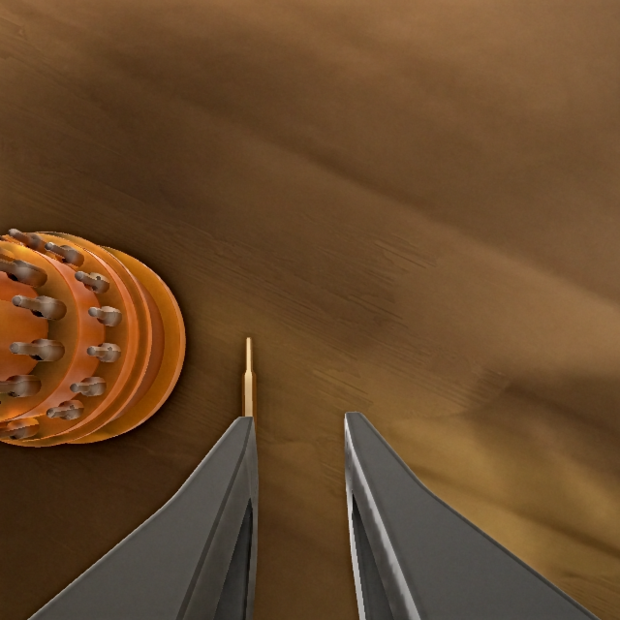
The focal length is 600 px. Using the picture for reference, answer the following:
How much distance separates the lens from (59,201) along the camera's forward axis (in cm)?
17.9

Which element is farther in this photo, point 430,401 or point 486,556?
point 430,401

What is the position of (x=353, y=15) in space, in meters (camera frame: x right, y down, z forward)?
(0.013, -0.092, 0.186)

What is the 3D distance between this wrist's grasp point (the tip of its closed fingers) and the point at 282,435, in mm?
60

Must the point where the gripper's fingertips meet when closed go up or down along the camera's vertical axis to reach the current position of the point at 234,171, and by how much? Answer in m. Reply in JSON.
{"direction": "up", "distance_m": 0.067}

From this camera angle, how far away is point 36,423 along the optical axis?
13.0 cm

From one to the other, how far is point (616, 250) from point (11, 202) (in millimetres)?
182

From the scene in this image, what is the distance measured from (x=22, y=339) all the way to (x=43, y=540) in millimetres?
89

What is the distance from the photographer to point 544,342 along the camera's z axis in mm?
176

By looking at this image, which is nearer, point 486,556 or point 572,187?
point 486,556

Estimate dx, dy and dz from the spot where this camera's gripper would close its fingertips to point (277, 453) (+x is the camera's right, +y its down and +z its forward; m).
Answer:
(-0.008, 0.017, 0.058)

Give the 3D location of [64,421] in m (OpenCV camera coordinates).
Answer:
(-0.054, 0.024, 0.131)

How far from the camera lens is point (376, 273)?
0.178m

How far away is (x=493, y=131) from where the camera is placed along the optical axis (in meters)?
0.183

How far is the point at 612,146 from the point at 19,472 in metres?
0.201

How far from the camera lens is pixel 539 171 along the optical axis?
7.14 inches

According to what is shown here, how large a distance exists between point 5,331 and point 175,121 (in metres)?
0.102

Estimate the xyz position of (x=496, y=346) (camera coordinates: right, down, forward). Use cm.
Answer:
(5.5, 1.1, 17.6)

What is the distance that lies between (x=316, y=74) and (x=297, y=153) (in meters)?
0.026

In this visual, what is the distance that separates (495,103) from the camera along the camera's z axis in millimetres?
184

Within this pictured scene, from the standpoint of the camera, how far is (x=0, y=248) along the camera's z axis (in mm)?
114

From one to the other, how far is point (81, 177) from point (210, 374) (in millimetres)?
71

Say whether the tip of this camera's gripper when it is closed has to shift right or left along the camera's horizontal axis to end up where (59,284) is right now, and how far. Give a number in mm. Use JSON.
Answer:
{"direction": "left", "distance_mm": 48}

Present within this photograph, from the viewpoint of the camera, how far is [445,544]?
2.52 inches
